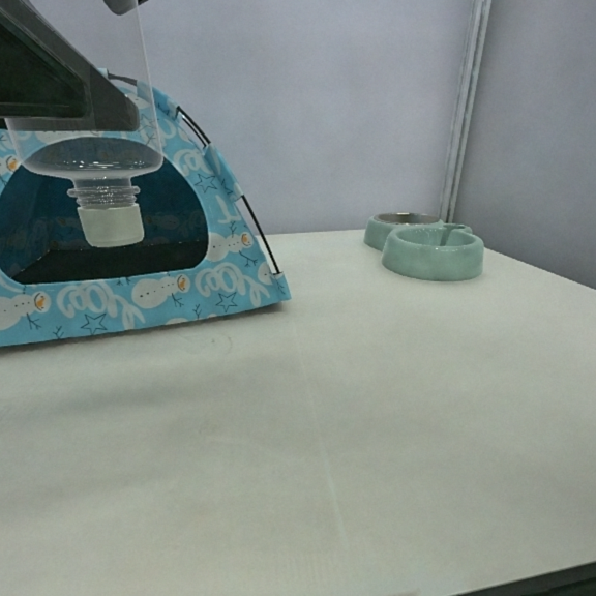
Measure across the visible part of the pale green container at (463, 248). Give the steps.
Actual size ≈ 21.0 cm
Opposite edges: (371, 247), (484, 252)
Size in the image = √((484 - 371)² + (252 - 247)²) = 113 px
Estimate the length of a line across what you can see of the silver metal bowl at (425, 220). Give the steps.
Actual size ≈ 13.1 cm
Opposite edges: (373, 216), (439, 220)
Size in the image = √((439 - 373)² + (220 - 216)²) = 66 px
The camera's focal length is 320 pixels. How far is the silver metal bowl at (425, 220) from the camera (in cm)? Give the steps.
Distance from the camera = focal length × actual size / size in the image = 320 × 13.1 / 66 = 63.5 cm
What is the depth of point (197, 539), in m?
0.162
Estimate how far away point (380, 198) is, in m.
0.801
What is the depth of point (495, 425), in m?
0.224
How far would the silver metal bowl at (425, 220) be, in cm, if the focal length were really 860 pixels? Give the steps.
Distance from the camera = focal length × actual size / size in the image = 860 × 13.1 / 66 = 170.7 cm
